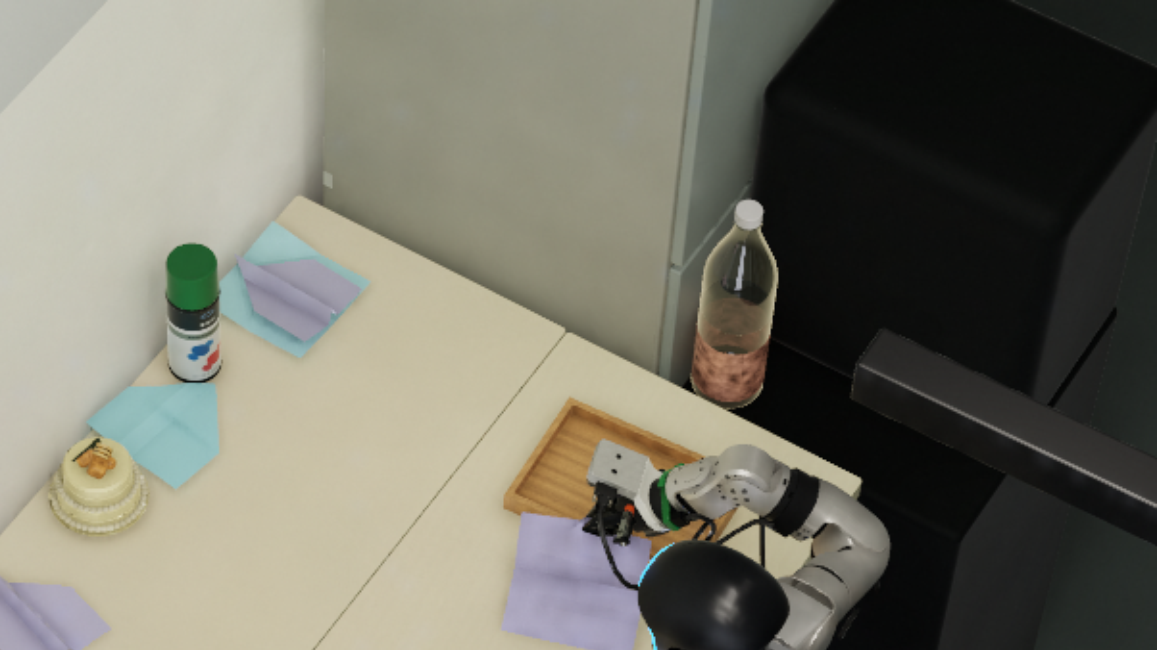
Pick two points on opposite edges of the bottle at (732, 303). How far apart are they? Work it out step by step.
Actual size ≈ 8.5 cm
Opposite edges: (699, 299), (774, 309)
Apparent size = sqrt((774 - 699)^2 + (309 - 299)^2) = 76 px
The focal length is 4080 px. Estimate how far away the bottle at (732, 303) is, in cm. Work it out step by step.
Depth = focal length * actual size / apparent size = 4080 * 8.5 / 76 = 456.3 cm
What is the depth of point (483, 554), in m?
4.55
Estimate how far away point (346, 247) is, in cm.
481.9
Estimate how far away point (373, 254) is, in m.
4.81
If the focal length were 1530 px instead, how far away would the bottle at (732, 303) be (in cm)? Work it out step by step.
Depth = focal length * actual size / apparent size = 1530 * 8.5 / 76 = 171.1 cm
